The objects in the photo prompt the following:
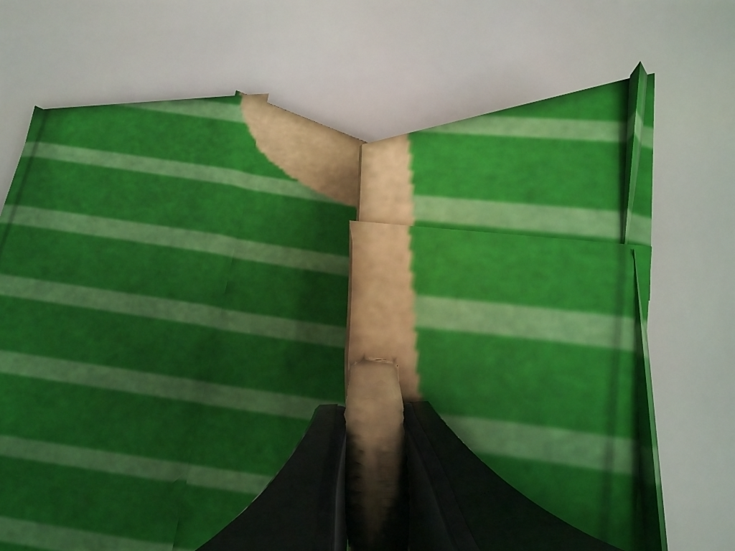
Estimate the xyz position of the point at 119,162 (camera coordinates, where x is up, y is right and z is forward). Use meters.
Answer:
(0.042, -0.092, 0.205)

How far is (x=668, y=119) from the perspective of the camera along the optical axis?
0.223m

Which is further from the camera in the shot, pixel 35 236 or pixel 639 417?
pixel 35 236

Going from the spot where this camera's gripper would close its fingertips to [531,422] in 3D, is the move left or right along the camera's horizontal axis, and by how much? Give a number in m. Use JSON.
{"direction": "right", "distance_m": 0.034}

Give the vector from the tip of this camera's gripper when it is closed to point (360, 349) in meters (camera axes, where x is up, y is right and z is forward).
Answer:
(0.020, -0.003, 0.004)

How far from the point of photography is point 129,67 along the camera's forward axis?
22.6 centimetres

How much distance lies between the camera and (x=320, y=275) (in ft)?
0.653

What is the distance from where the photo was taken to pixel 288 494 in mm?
83

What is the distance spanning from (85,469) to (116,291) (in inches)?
2.33

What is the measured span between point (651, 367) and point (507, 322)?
0.104 metres

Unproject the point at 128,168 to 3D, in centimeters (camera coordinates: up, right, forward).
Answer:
(4.0, -8.9, 20.5)

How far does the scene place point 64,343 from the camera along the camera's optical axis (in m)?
0.189

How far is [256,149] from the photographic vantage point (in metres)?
0.210

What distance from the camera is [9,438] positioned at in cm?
18.1

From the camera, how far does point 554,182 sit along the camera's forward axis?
13.6cm

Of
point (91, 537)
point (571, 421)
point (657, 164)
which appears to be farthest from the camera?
point (657, 164)

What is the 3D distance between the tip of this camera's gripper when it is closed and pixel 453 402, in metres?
0.020

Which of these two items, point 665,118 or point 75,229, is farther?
point 665,118

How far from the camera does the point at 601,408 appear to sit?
118 millimetres

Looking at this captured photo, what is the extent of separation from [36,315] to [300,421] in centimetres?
9.9

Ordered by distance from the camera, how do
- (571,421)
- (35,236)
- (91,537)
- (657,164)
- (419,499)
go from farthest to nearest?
(657,164) → (35,236) → (91,537) → (571,421) → (419,499)

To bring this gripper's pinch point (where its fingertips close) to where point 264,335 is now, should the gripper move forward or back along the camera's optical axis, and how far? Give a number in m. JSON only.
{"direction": "forward", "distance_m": 0.071}

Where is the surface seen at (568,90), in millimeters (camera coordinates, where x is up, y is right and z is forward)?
(76, 82, 226)

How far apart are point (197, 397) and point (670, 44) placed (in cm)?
23.5

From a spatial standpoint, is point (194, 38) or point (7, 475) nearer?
point (7, 475)

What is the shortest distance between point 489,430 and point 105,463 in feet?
0.424

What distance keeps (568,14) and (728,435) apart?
0.177 metres
